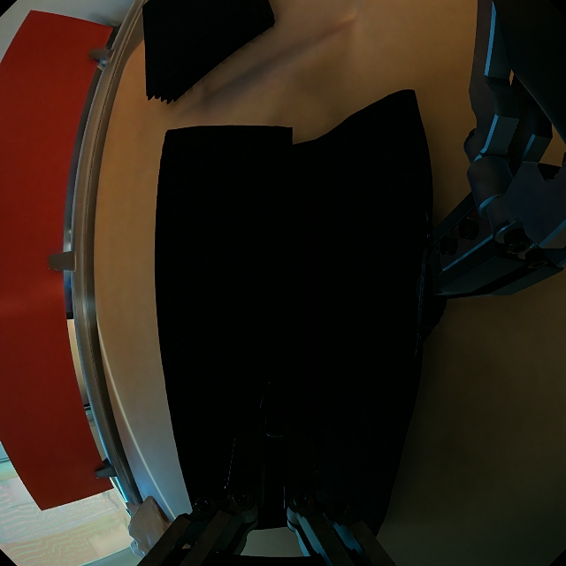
To bring the tool in line with the folded black towel seen at (259, 14), nudge it left.
Ignoring sideways offset, the folded black towel seen at (259, 14) is ahead of the fingertips along the tool axis by 10.2 cm.
